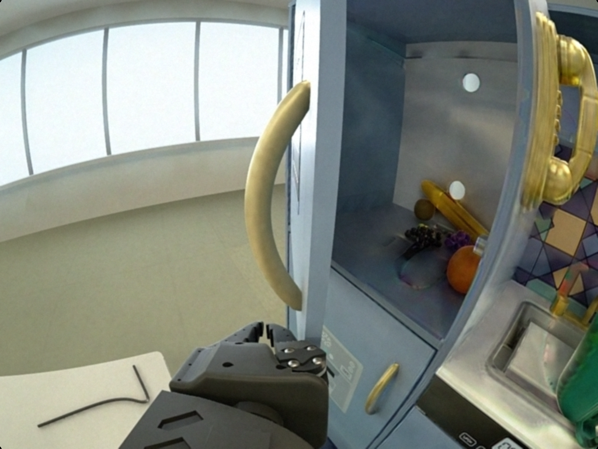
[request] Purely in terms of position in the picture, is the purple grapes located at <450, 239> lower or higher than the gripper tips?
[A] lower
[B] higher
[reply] B
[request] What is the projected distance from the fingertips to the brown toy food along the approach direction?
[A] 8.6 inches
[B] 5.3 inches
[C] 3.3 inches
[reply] A
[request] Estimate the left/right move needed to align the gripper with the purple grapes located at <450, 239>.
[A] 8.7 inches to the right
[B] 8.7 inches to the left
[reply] A
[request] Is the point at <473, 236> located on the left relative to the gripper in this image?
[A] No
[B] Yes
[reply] A
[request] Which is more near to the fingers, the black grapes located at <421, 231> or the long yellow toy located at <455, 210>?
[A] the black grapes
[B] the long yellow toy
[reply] A
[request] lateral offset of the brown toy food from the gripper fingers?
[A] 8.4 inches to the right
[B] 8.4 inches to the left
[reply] A
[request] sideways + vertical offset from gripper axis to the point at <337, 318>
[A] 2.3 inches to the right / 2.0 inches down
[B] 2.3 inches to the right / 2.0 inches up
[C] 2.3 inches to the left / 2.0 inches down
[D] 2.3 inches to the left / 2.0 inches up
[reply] A
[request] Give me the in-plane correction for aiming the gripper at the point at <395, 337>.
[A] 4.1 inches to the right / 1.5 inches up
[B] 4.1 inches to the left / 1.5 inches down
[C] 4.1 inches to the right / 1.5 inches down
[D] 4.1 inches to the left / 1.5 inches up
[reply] C
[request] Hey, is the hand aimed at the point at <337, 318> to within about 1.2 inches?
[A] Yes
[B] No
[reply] B
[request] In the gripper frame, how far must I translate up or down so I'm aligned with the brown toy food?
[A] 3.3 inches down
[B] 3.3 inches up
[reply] B
